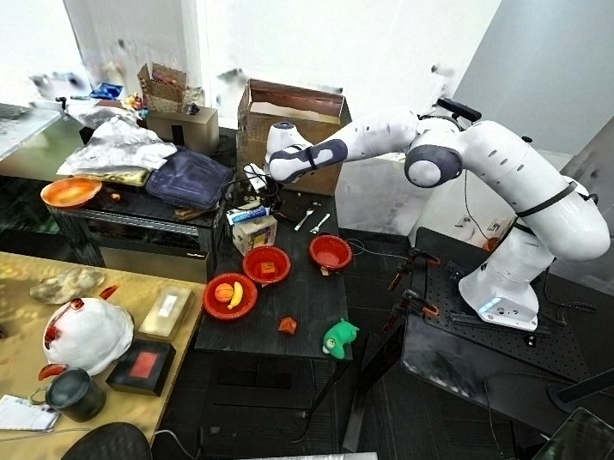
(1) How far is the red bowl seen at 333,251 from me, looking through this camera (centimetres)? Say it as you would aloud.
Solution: one hundred twenty-four centimetres
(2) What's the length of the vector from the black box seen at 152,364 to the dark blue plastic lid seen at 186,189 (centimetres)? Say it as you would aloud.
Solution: sixty-five centimetres
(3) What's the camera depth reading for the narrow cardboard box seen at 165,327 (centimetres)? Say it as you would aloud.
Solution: eighty-three centimetres
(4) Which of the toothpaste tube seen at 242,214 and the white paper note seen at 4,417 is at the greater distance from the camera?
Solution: the toothpaste tube
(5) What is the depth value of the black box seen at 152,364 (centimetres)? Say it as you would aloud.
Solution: seventy-five centimetres
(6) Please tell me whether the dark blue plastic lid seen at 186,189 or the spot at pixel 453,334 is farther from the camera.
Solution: the dark blue plastic lid seen at 186,189
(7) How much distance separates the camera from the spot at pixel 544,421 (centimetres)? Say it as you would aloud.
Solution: seventy-two centimetres
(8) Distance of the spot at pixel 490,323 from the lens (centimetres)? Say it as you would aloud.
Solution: eighty-five centimetres
